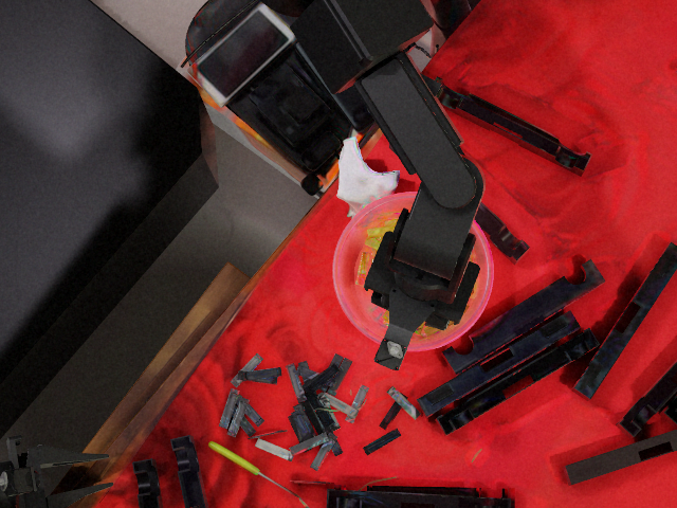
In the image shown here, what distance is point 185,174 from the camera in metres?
2.036

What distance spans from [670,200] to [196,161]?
62.3cm

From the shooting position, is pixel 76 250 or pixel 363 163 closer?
pixel 363 163

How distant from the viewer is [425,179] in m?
1.448

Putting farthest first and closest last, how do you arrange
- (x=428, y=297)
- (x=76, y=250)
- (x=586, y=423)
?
(x=76, y=250)
(x=586, y=423)
(x=428, y=297)

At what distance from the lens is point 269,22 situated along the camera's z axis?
2.166m

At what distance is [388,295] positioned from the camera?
1.557 m

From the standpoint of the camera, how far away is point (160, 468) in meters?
1.717

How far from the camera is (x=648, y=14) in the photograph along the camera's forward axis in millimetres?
1788

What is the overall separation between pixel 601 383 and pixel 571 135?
0.278m

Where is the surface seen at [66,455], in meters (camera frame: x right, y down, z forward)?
(-0.286, 0.212, 1.663)

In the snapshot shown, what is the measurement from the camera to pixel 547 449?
5.601ft

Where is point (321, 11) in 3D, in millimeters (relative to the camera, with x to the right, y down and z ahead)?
(-16, -219, 1430)

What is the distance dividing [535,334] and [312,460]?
0.908 feet

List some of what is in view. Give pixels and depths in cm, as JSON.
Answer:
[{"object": "housing", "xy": [475, 375], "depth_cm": 169.4}, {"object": "long black strip", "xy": [455, 101], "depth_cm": 176.3}, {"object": "white tissue", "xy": [364, 180], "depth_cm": 171.0}]

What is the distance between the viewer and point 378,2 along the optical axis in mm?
1427

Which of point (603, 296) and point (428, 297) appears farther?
point (603, 296)

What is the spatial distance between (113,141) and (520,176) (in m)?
0.568
